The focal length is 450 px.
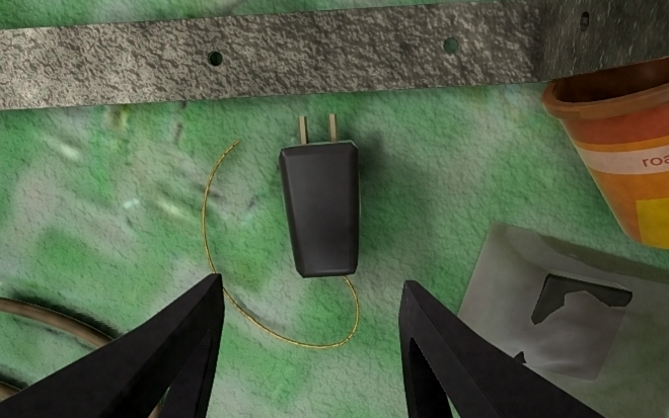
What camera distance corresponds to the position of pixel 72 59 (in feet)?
0.512

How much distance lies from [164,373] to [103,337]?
11.2 cm

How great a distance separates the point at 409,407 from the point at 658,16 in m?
0.101

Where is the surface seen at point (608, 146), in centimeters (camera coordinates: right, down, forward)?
(7.3, -1.7, 12.3)

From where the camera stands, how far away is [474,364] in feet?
0.243

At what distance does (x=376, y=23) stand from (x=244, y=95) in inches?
2.00

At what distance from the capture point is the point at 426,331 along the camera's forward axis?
0.095 m

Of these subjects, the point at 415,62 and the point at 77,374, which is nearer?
the point at 77,374

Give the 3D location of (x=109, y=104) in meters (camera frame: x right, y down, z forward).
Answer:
(-0.080, -0.037, 0.160)

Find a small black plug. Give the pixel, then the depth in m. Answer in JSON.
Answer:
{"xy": [332, 218], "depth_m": 0.143}

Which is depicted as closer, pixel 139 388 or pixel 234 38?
pixel 139 388

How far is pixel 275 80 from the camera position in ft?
0.511

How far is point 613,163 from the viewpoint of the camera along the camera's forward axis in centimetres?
12.6

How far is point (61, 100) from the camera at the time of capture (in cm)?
15.9

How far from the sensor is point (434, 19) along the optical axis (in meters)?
0.151

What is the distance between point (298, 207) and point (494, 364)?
8.3 centimetres

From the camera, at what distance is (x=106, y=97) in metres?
0.158

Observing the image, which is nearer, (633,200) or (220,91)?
(633,200)
